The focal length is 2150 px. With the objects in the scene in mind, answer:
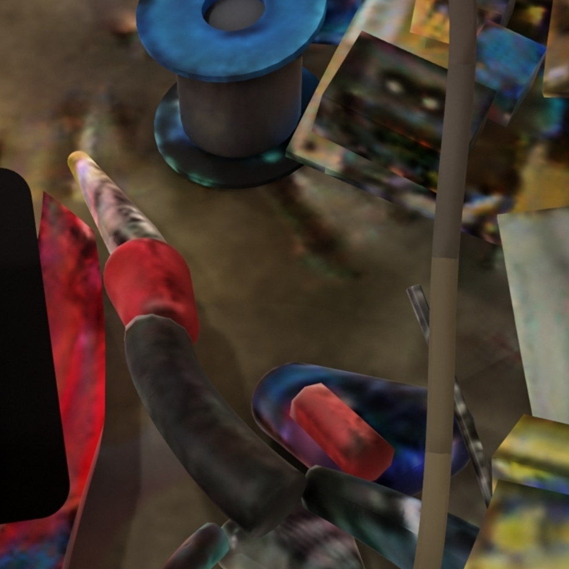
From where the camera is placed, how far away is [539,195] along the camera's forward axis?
1.649 feet

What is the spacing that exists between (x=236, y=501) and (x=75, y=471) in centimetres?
5.4

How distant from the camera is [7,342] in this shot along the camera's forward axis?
15.51 inches

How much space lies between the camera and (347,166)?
504mm

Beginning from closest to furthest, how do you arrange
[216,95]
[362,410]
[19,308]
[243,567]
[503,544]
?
[503,544]
[19,308]
[243,567]
[362,410]
[216,95]

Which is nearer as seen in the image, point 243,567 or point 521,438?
point 521,438

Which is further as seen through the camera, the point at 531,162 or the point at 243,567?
the point at 531,162

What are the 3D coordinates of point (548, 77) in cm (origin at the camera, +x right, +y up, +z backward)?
(5.8, 4.5, -47.0)

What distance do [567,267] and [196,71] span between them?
4.59 inches

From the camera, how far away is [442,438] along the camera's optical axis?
1.342ft

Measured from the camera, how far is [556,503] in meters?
0.37

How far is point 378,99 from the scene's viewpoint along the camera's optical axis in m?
0.49

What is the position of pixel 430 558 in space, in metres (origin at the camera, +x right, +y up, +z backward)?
(0.028, -0.052, -0.407)

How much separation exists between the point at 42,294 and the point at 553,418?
0.439 feet

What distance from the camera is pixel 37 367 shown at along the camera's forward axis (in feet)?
1.29

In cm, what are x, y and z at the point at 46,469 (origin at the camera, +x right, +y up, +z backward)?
(-4.3, -3.4, -39.2)

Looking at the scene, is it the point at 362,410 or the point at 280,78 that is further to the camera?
the point at 280,78

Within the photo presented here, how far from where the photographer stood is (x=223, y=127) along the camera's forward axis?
56.7 centimetres

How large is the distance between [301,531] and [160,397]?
0.04 m

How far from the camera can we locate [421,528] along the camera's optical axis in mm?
409

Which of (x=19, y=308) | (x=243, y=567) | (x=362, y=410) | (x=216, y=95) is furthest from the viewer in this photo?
(x=216, y=95)

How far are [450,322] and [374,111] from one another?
0.09 metres
